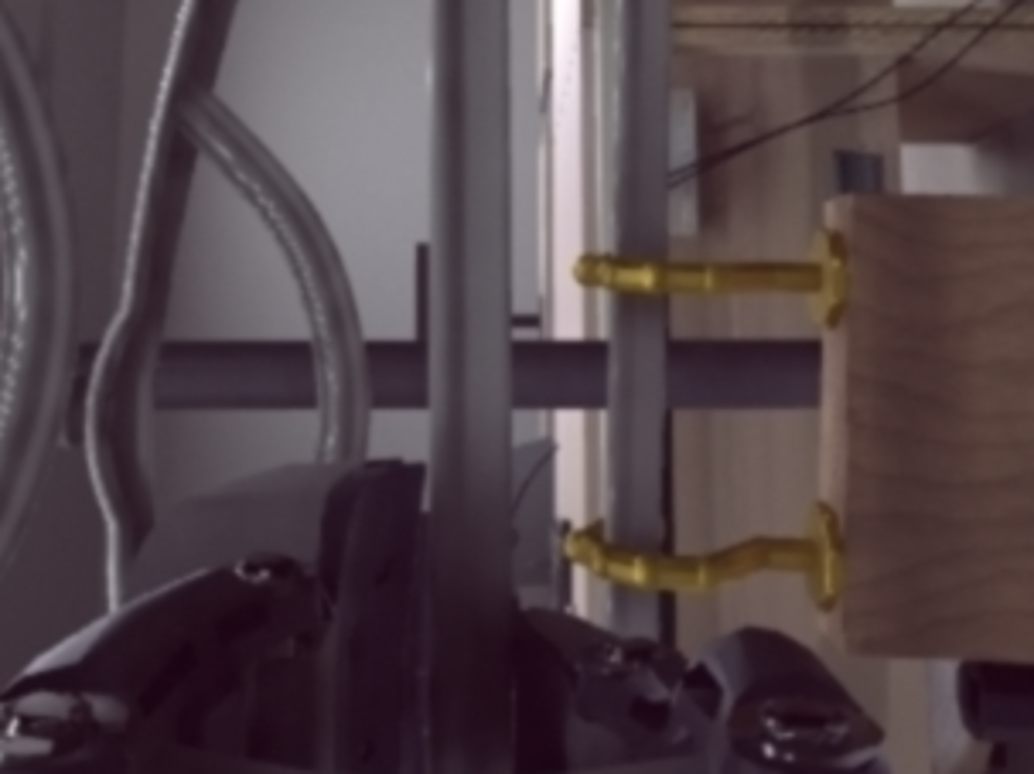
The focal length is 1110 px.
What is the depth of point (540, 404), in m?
0.321
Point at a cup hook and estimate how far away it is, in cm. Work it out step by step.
Pixel: (769, 554)
Opposite edges: (567, 557), (842, 557)
Apparent size = 842 - 567 = 275 px
Real size ≈ 4.9 cm
Depth = focal length * real size / apparent size = 1110 * 4.9 / 275 = 19.8 cm
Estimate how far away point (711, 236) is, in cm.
145.6
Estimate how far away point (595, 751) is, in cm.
9.1
